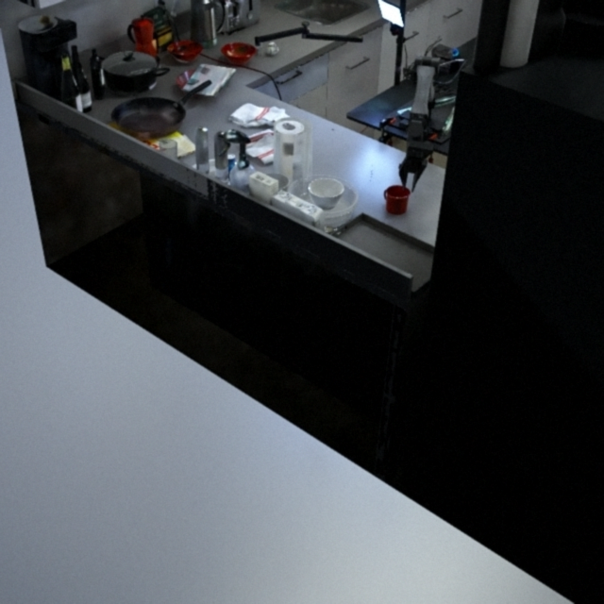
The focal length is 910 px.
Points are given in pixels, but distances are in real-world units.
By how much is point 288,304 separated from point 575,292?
1.41 metres

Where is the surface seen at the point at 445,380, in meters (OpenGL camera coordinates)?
(0.485, -0.266, -3.071)

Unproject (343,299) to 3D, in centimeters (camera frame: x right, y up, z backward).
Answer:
(15.8, 0.9, -343.4)

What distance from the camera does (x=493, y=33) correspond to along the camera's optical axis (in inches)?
92.16

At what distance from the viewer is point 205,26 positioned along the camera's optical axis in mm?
4408

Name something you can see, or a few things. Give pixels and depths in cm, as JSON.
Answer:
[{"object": "white paper towel roll", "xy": [297, 151], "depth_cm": 332.6}, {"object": "white bowl", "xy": [325, 198], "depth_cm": 329.5}, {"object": "spray bottle", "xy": [236, 177], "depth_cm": 331.3}, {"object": "silver container", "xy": [200, 30], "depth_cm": 441.7}, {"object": "dark pan", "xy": [151, 111], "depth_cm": 395.5}, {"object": "red cup", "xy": [400, 197], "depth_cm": 333.5}]

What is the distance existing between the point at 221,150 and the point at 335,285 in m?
0.66

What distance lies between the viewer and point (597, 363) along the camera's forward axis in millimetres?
2603

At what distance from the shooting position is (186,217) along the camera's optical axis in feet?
12.62

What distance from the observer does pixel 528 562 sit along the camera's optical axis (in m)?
3.26

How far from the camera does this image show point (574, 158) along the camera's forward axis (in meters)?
2.33

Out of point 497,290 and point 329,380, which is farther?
point 329,380

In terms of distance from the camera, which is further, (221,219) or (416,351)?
(221,219)

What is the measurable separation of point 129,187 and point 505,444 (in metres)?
2.62

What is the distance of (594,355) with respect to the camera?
2597mm

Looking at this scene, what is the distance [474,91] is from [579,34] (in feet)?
1.23

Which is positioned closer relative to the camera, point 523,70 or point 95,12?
point 523,70

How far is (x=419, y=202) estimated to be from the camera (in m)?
3.46
